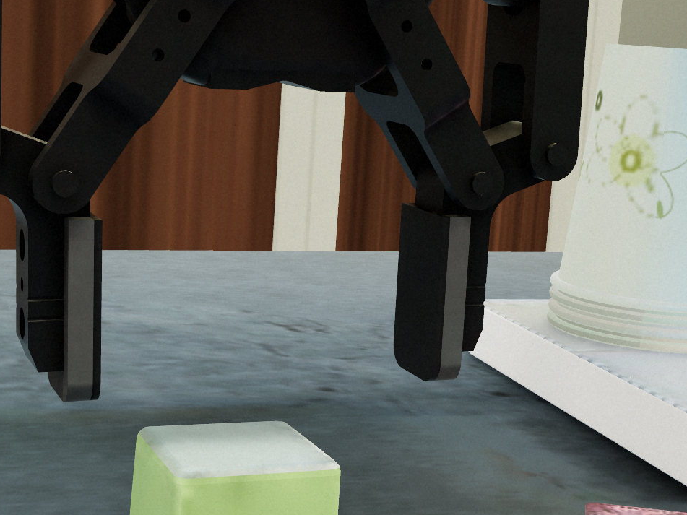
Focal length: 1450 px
point (274, 230) depth:
128.5 cm.
farther of point (22, 294) and point (685, 500):
Point (685, 500).
point (138, 240) range from camera:
122.3 cm.
spatial distance point (22, 294) to point (449, 459):
17.9 cm.
point (12, 253) vs point (76, 392) farther:
Point (12, 253).
